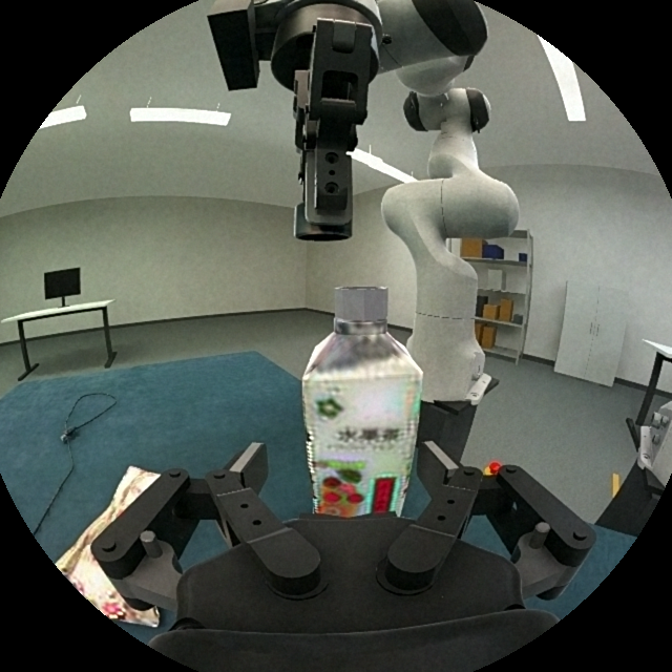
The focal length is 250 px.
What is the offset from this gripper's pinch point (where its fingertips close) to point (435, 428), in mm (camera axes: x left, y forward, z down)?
(-159, 238, 84)

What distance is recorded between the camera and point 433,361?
1.262ft

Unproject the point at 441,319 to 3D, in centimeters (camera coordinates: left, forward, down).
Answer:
(-16.6, 37.0, -2.6)

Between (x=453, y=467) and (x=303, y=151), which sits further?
(x=303, y=151)

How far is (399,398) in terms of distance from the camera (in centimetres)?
11.1

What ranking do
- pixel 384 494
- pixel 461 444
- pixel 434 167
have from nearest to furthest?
pixel 384 494 → pixel 434 167 → pixel 461 444

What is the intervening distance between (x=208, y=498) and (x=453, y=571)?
8.6cm

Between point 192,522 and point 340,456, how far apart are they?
3.12 inches

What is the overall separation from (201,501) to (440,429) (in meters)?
0.374

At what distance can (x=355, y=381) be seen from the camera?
0.357ft

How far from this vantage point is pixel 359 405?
0.366 feet

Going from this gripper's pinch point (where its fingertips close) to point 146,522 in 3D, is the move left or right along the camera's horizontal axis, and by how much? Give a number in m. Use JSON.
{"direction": "left", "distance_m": 0.059}

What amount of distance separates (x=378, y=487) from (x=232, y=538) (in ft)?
0.301

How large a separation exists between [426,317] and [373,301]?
0.998ft

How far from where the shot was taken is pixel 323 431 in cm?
11.5

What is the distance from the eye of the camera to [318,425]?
114 mm

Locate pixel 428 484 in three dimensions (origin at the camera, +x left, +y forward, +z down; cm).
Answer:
(-4.6, 10.4, 7.4)

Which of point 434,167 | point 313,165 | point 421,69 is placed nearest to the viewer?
point 313,165

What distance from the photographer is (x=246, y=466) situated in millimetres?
94

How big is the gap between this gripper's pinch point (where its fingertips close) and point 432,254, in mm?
337

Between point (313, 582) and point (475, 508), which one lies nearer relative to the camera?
point (313, 582)

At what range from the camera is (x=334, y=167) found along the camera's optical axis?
3.74 inches

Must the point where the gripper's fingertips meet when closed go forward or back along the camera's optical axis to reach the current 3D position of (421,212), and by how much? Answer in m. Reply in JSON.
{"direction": "forward", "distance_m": 0.226}

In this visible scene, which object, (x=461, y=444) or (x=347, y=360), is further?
(x=461, y=444)

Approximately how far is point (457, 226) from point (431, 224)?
0.044 metres

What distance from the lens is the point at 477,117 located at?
336 mm

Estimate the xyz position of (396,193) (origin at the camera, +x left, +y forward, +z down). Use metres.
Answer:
(-0.105, 0.379, -0.248)
